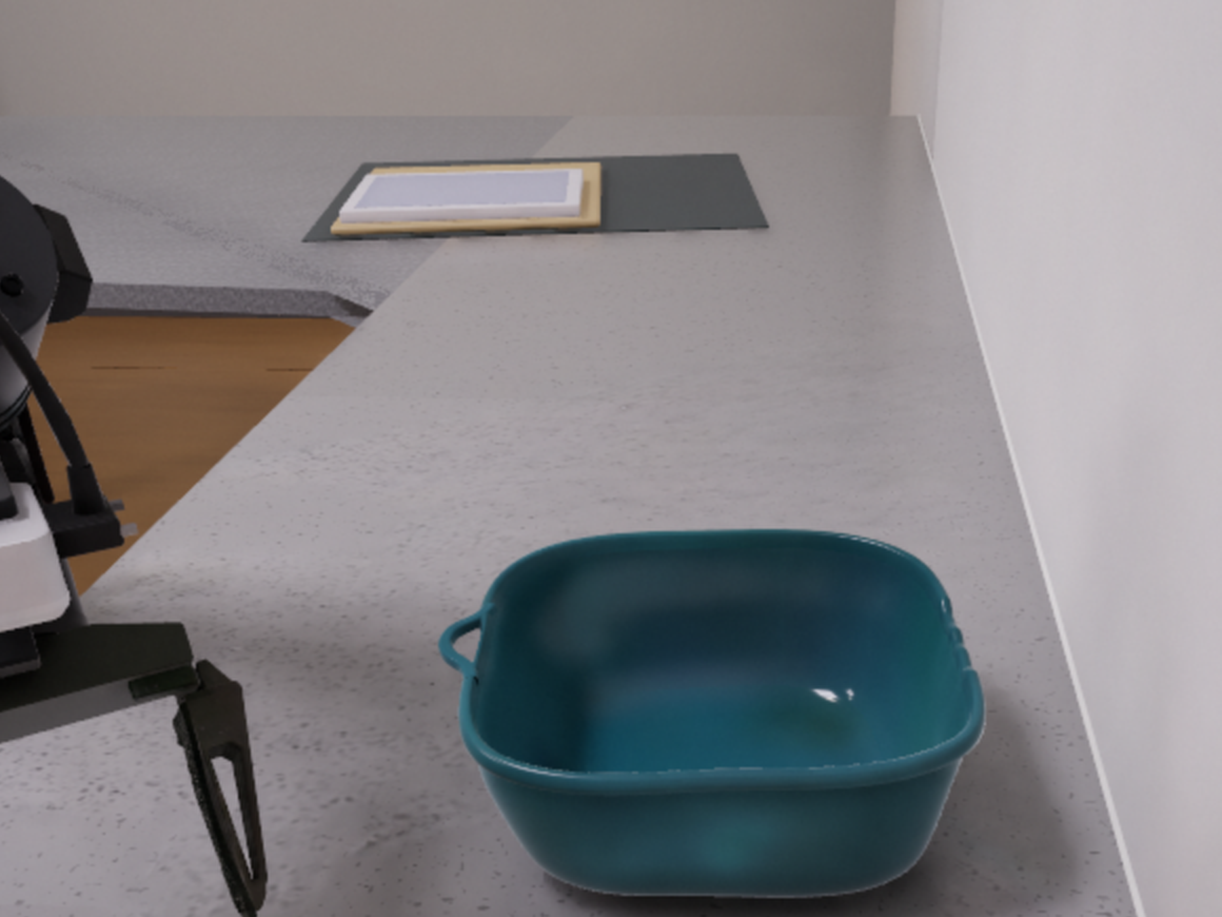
**Edge to edge, how wide is the teal container at 746,690? No need to be exact.**
0.2 m

**the depth at the dark mat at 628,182? No need to be exact.**
1.7 m

